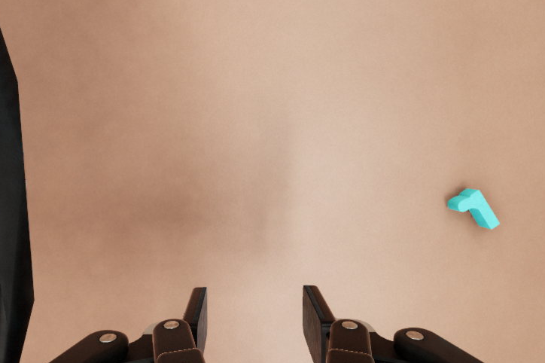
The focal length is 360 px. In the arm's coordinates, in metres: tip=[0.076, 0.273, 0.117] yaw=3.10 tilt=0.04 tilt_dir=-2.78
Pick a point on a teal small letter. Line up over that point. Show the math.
Teal small letter: pixel (488, 220)
Spot straight below the gripper: (247, 264)
Gap right in the image ≈ 0.146 m
Gap up in the image ≈ 0.029 m
Image right, in the arm's axes = (cos(yaw), sin(yaw)) = (cos(3.10), sin(3.10)) = (-0.999, 0.042)
Image up, in the arm's axes = (-sin(yaw), cos(yaw)) = (-0.042, -0.999)
Move = gap right × image right + gap up × image up = 0.146 × (-0.999, 0.042) + 0.029 × (-0.042, -0.999) = (-0.147, -0.023) m
New position = tip + move = (0.076, 0.273) + (-0.147, -0.023) = (-0.071, 0.250) m
Distance to move = √((-0.147)² + (-0.023)²) = 0.149 m
Lined up before moving (within 0.02 m)? 0.149 ≥ 0.02, so no
